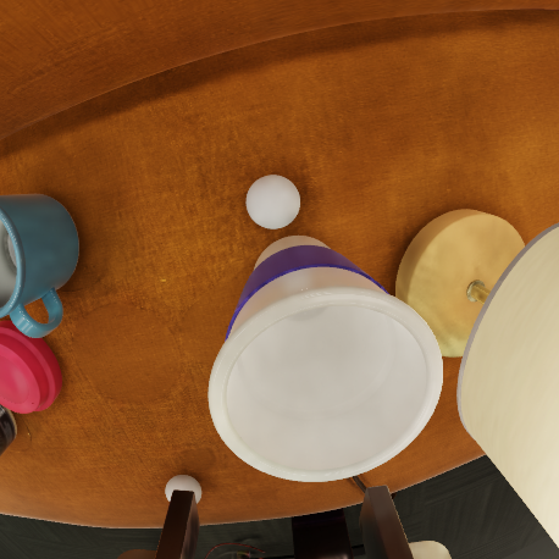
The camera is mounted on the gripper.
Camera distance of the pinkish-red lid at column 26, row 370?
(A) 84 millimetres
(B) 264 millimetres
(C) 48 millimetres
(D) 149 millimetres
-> B
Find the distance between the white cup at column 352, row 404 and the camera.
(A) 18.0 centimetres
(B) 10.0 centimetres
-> A
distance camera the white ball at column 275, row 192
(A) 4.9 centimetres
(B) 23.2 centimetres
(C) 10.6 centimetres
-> B
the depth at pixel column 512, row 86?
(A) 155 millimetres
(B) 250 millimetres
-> B
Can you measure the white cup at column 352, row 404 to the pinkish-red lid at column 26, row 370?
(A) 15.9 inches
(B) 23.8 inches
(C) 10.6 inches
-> C
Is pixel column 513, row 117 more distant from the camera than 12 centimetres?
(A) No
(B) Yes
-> B
